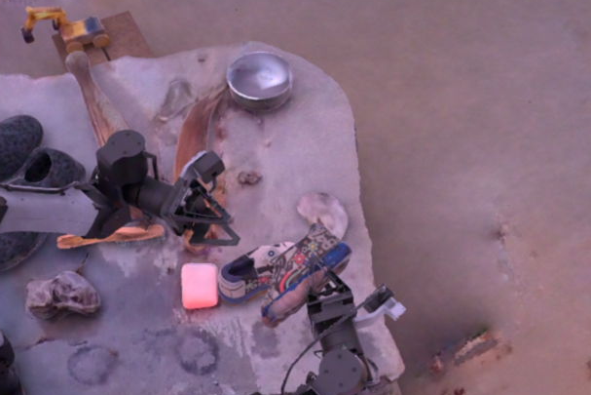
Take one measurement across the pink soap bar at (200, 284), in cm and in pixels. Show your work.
Physical size ~ 8.1 cm
Edges: (200, 263), (200, 307)
Size in the image = 307 - 263 = 44 px
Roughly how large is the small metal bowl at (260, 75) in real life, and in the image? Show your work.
Physical size ~ 14.2 cm
Edges: (227, 81), (293, 81)
Size in the image = 293 - 227 = 66 px
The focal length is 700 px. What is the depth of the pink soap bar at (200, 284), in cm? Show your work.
Depth = focal length * physical size / size in the image = 700 * 8.1 / 44 = 128.9 cm
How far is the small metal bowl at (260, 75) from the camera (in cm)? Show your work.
Depth = focal length * physical size / size in the image = 700 * 14.2 / 66 = 150.6 cm
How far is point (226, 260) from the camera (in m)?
1.293
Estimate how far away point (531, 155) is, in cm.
180.4
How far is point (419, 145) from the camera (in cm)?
183.6
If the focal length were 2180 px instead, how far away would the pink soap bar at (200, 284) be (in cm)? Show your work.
Depth = focal length * physical size / size in the image = 2180 * 8.1 / 44 = 401.3 cm
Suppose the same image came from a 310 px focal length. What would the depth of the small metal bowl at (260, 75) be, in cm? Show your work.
Depth = focal length * physical size / size in the image = 310 * 14.2 / 66 = 66.7 cm
